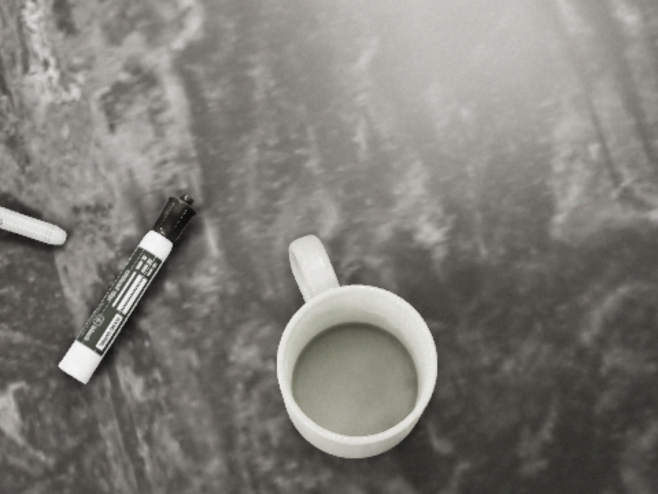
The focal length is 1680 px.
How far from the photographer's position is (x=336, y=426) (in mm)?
944

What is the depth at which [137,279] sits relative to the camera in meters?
0.952

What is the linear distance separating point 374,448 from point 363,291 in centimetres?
8.6

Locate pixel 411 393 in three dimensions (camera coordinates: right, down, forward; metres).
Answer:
(0.047, 0.082, 0.948)

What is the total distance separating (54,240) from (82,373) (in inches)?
3.15

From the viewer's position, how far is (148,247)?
3.134ft

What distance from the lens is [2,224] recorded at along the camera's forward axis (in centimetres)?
96.5

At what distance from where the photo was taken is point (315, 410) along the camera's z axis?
3.104ft

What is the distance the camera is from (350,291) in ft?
2.856

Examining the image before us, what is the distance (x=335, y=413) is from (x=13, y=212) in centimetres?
21.8

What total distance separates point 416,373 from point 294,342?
0.288 ft

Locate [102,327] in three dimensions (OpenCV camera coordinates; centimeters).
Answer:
(-12.7, 4.5, 94.5)

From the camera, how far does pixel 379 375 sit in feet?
3.117

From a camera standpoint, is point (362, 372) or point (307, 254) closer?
point (307, 254)

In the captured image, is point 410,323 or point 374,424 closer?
point 410,323

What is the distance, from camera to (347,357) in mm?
952

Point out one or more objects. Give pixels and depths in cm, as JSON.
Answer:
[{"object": "white mug", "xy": [372, 404], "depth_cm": 94.7}]
